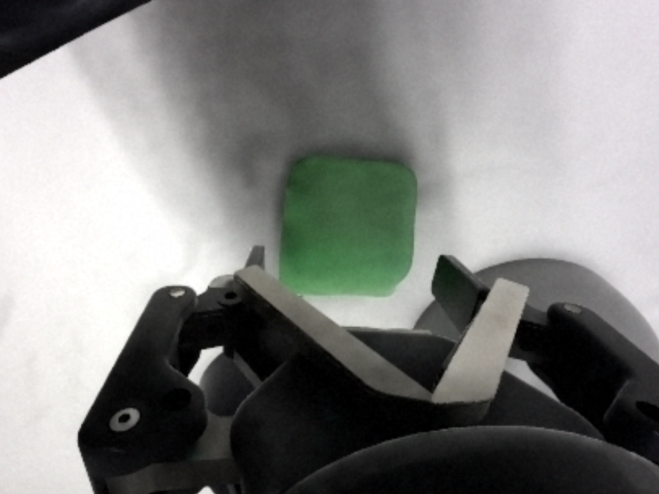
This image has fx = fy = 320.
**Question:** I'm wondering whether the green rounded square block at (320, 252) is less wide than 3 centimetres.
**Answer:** No

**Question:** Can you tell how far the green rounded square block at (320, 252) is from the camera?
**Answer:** 18 centimetres

